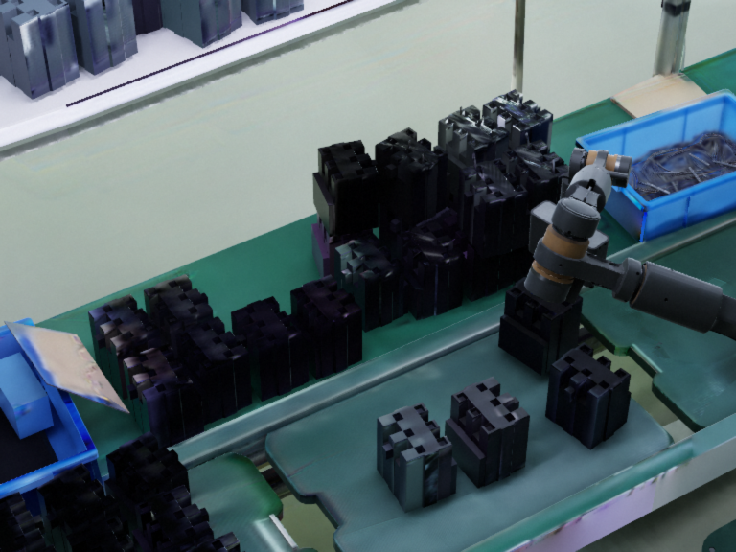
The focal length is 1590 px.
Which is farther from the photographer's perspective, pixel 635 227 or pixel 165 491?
pixel 635 227

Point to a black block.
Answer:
[499,448]

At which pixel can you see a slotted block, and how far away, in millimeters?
[583,398], 2652 millimeters

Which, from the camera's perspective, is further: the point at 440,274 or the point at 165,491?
the point at 440,274

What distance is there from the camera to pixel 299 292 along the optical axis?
2.79 metres

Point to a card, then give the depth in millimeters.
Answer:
(66, 354), 2687 millimeters

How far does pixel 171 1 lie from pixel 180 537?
798 millimetres

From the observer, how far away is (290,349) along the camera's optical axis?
2.72 meters

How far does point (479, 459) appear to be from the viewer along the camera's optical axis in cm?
257.3

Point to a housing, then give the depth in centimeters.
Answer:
[149, 389], 260.0 centimeters

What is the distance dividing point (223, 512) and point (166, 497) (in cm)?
15.9

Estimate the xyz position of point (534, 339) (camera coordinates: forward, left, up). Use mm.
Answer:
(2746, -287, -110)

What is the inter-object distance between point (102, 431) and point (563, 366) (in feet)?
2.59

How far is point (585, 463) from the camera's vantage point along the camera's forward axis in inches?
104.77

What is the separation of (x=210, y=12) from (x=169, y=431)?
72.4 cm

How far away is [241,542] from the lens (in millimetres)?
2532

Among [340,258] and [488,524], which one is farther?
[340,258]

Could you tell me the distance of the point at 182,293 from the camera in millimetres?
2776

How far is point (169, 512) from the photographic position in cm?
241.6

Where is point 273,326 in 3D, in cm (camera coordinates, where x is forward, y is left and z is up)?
(271.3, 16.1, -8.6)

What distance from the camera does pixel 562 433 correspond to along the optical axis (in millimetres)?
2711
